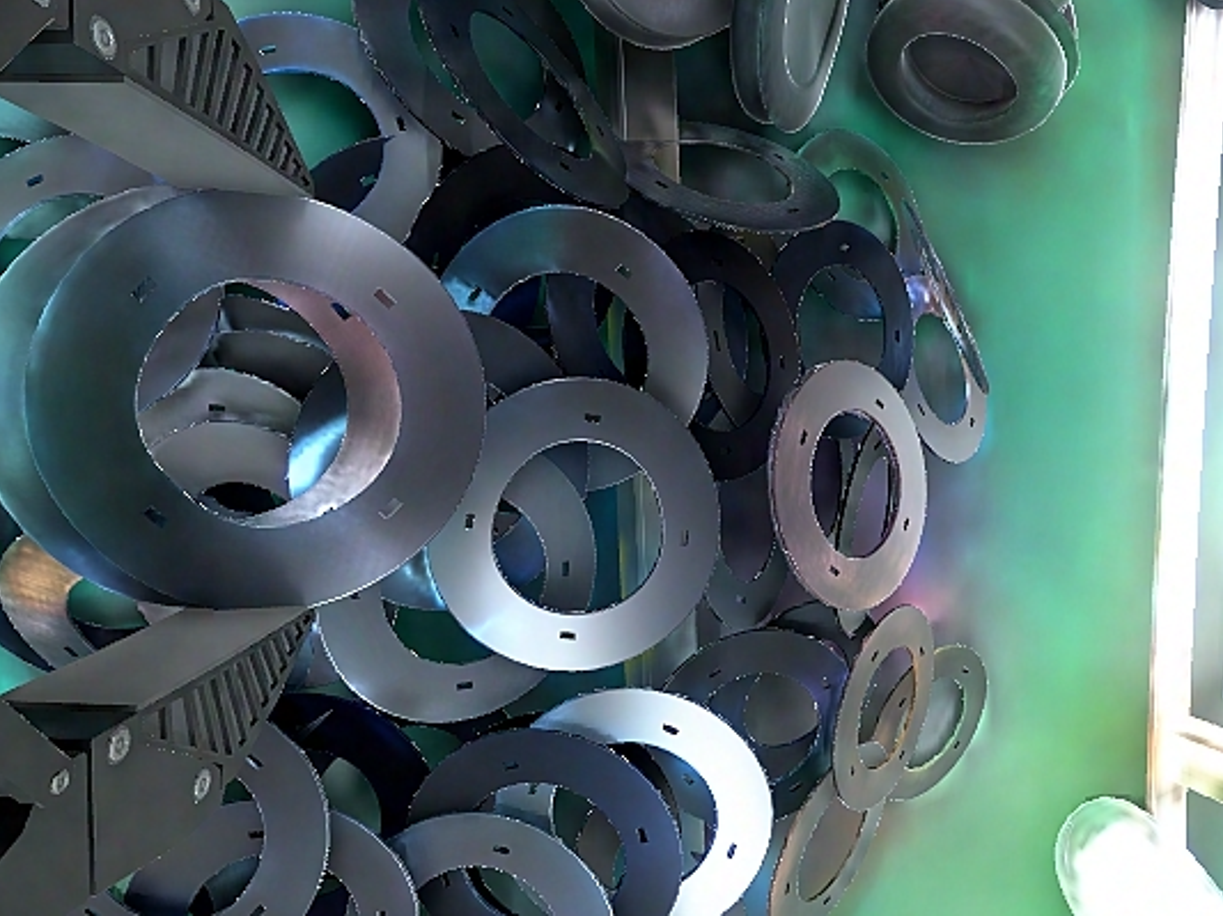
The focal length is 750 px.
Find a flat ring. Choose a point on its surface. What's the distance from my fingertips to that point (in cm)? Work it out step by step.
Where the fingertips would meet: at (295, 403), depth: about 19.9 cm
Flat ring: at (102, 453), depth: about 16.5 cm
Ahead = object depth - fingertip depth = 16.5 - 19.9 = -3.4 cm
Right of the fingertips: about -2.8 cm
Down from the fingertips: about 1.3 cm
Distance = sqrt(ahead^2 + right^2 + down^2) = sqrt((-3.4)^2 + (-2.8)^2 + 1.3^2) = 4.6 cm
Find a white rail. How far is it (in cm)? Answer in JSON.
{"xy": [1187, 281], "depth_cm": 50.3}
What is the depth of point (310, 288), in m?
0.17
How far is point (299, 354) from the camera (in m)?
0.23
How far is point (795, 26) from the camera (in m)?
0.31
